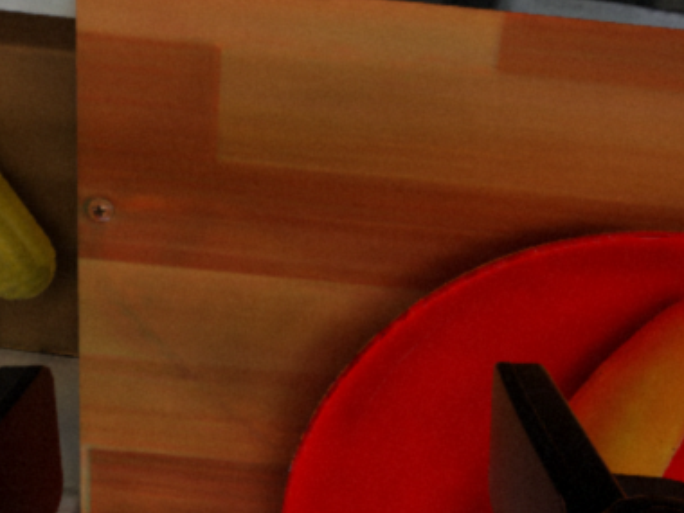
> What depth does the camera see the yellow corn at (11, 242) at?
(A) 6 cm
(B) 29 cm
(C) 3 cm
(D) 13 cm
B
> how far away is the spot at (11, 438) from the camera in this shot
(A) 7 cm
(B) 3 cm
(C) 10 cm
(D) 5 cm
C
> What is the depth value of the spot at (272, 422)?
(A) 23 cm
(B) 50 cm
(C) 11 cm
A
> What is the true 3D distance from the yellow corn at (11, 242) to the spot at (319, 74)?
(A) 113 cm
(B) 58 cm
(C) 29 cm
(D) 15 cm
D
